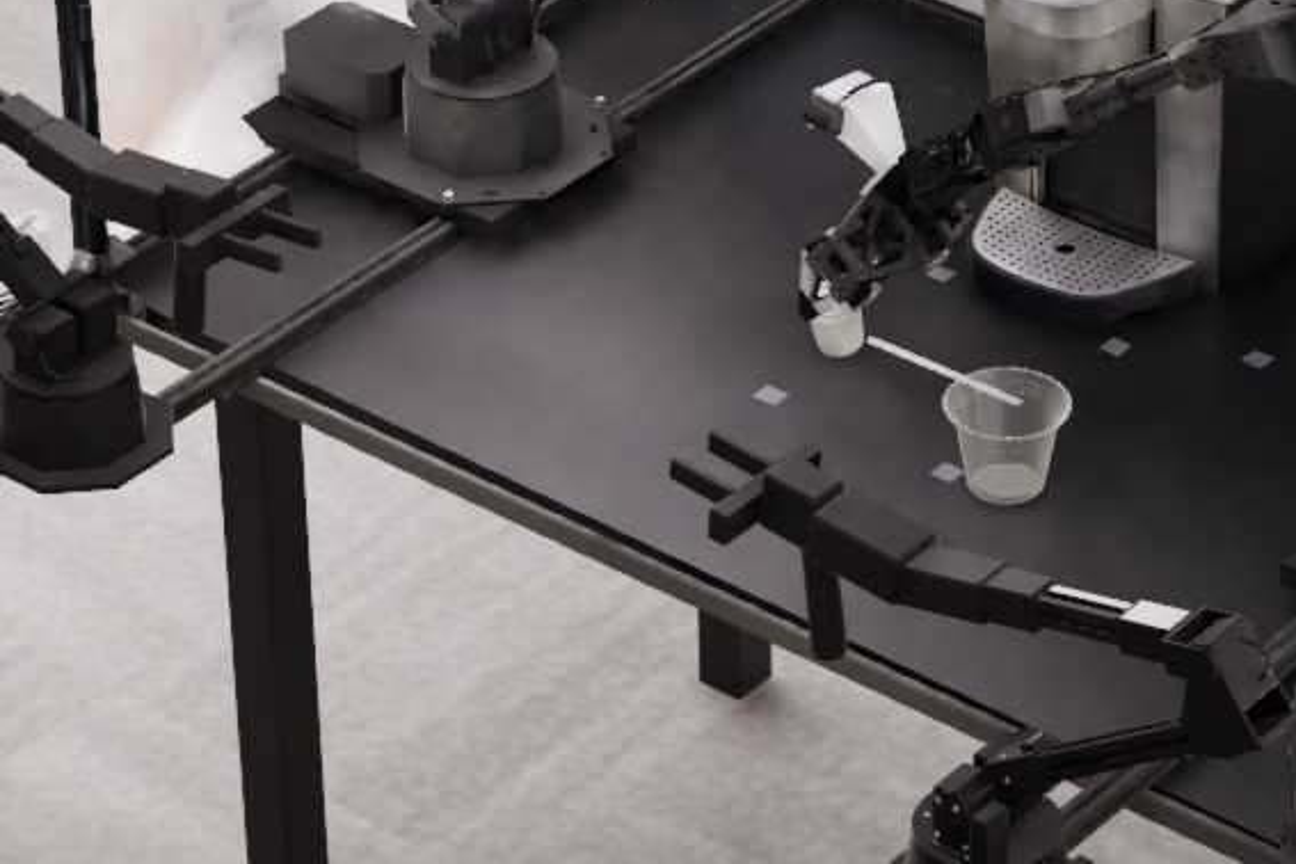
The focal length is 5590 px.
For this image, determine the depth of the clear plastic cup. In meters, please. Return JSON. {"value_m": 4.18}
Would you mind estimating how wide the clear plastic cup is (meters)? Return JSON. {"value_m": 0.08}
What's the distance between the clear plastic cup @ x=988, y=426 and the perforated drip tray @ x=1029, y=236 (meters)? Return JSON. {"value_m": 0.27}
